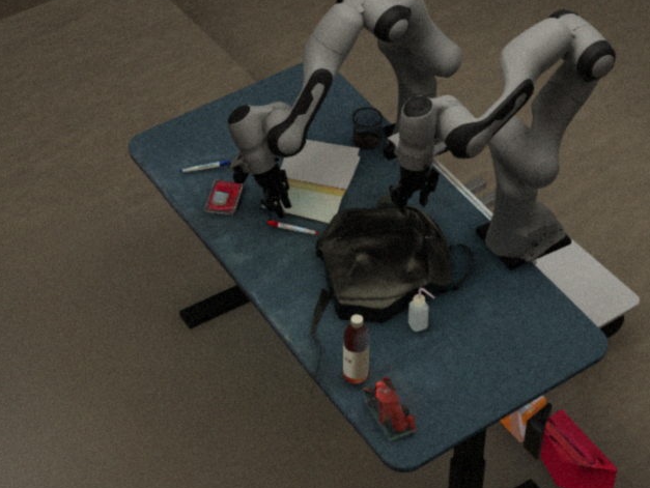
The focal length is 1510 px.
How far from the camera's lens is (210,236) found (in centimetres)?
420.1

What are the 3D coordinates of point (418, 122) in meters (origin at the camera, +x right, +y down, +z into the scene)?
(0.222, -0.289, 3.590)

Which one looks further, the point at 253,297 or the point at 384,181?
the point at 384,181

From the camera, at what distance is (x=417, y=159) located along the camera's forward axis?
12.032 ft

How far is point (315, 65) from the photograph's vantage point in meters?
3.88

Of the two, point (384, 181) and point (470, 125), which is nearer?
point (470, 125)

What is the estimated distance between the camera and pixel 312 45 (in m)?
3.89

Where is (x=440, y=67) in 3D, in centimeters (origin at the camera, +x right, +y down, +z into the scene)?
(31.8, -48.7, 416.4)

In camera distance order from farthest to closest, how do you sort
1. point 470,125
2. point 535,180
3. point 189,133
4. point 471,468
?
point 189,133, point 471,468, point 535,180, point 470,125

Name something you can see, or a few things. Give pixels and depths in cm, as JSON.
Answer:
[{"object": "black mesh pen cup", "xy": [371, 138], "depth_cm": 442.1}, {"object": "red flat case", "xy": [235, 197], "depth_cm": 429.7}, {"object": "red angular block", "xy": [565, 464], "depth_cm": 440.8}, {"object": "red drink bottle", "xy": [350, 366], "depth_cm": 377.1}, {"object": "dark backpack", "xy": [385, 283], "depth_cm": 397.1}]

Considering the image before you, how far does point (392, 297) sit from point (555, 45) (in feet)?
2.59

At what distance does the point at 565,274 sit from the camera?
486.1 cm

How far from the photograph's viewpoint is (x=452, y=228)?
4215 mm

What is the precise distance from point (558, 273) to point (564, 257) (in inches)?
2.97

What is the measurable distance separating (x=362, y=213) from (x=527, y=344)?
62.0cm

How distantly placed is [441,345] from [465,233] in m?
0.42

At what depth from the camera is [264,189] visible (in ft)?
13.42

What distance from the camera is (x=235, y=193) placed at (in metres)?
4.31
